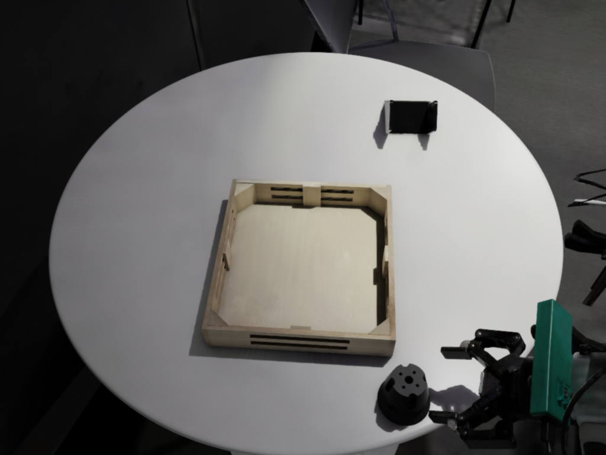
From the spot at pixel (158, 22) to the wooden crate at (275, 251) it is 102 cm.
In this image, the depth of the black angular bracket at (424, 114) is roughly 112 cm.
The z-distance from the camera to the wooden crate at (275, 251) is 96 cm.
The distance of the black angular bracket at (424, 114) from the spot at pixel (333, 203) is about 28 cm.
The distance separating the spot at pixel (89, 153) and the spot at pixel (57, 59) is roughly 41 cm.
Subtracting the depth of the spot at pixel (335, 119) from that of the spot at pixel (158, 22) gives 48 cm.
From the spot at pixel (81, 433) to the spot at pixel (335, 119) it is 138 cm.
